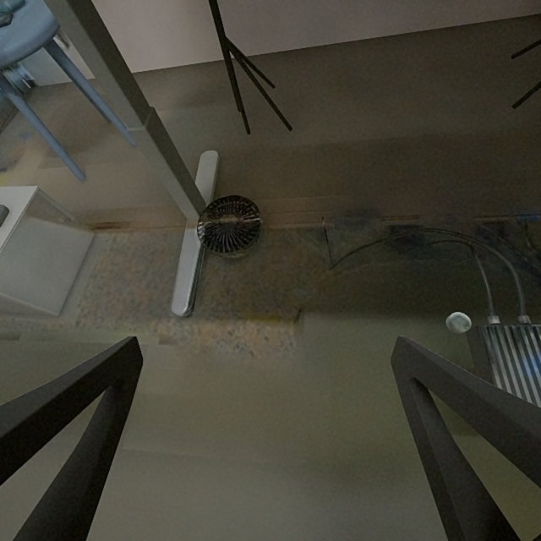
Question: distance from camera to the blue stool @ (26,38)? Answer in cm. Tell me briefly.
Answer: 81.2cm from the camera.

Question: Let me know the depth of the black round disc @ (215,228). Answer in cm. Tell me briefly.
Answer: About 85.3cm from the camera.

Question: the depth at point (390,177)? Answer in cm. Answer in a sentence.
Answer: The camera is 94.6cm from point (390,177).

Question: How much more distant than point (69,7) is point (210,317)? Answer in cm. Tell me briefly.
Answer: 37.3cm, approximately.

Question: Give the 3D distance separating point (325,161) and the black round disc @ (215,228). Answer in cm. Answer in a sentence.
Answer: I'd say 49.1cm.

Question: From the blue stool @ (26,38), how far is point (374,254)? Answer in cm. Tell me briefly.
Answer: Somewhere around 119.4cm.

